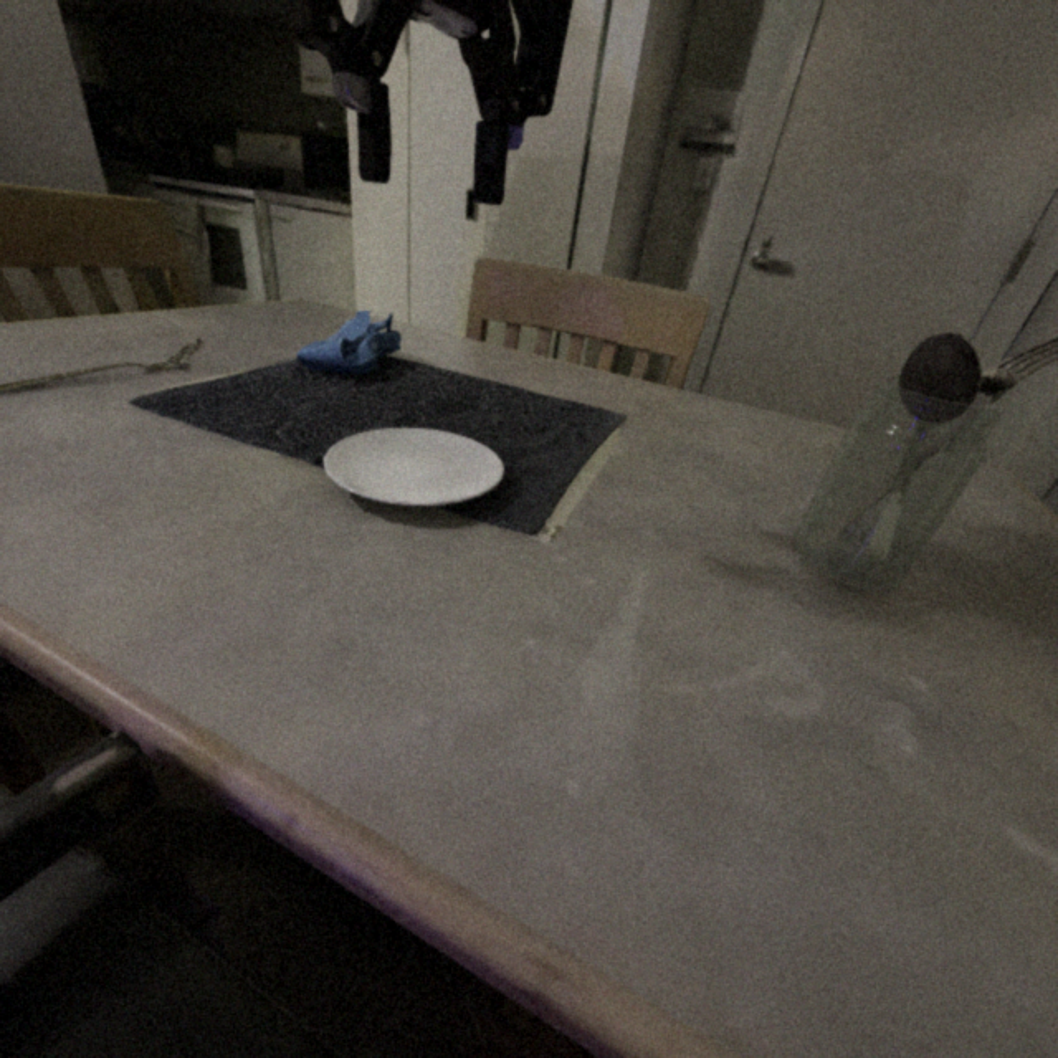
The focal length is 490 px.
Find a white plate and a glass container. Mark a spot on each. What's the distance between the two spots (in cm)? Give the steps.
White plate: at (420, 480), depth ≈ 38.9 cm
Glass container: at (928, 453), depth ≈ 29.5 cm
Offset in the image plane ≈ 32.5 cm
Depth offset = 38.9 - 29.5 = 9.4 cm
Straight-line distance = sqrt(offset in the image plane^2 + depth offset^2) = sqrt(32.5^2 + 9.4^2) = 33.8 cm
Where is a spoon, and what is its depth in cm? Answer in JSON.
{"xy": [951, 356], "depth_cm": 28.0}
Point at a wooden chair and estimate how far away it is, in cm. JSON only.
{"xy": [104, 235], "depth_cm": 76.6}
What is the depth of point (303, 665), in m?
0.23
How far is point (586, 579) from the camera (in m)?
0.32
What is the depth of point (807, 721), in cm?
24.3
